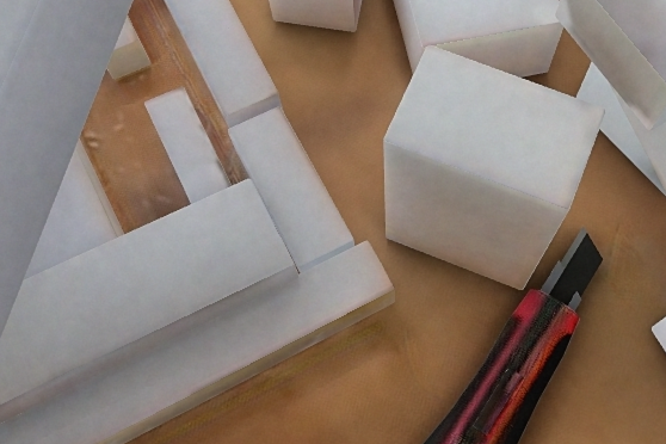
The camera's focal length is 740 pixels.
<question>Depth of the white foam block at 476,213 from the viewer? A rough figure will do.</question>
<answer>13 inches</answer>
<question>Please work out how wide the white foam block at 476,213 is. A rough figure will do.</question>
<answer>3 inches</answer>
